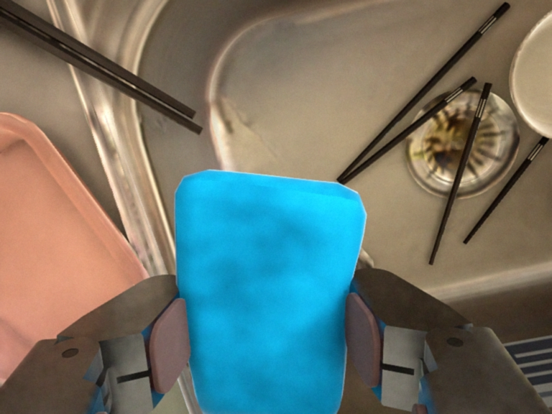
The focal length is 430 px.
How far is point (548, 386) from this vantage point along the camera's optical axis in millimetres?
353

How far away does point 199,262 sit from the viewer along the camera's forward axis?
0.552 ft

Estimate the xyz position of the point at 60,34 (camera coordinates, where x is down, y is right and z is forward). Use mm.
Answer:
(-95, -118, 233)

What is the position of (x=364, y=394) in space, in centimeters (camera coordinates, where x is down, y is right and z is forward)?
(17.2, 8.1, 39.1)

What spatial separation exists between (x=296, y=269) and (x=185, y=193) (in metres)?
0.053

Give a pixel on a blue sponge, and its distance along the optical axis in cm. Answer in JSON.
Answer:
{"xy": [255, 304], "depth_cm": 17.6}

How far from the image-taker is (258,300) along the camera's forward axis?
0.575ft

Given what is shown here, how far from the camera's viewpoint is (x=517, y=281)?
479 millimetres

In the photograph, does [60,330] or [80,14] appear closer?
[80,14]

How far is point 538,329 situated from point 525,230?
0.113 meters

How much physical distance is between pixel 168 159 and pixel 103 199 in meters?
0.064

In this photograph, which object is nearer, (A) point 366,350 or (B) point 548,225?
(A) point 366,350

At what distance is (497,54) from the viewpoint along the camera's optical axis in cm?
42.7

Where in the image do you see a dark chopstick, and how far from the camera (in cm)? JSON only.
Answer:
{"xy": [448, 67], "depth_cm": 42.3}

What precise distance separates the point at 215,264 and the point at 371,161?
0.317 meters

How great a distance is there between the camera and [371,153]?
0.459 meters

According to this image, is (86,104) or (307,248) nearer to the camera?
(307,248)

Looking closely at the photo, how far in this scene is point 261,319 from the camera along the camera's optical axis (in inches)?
7.00

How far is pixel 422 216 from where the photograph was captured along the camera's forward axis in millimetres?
476
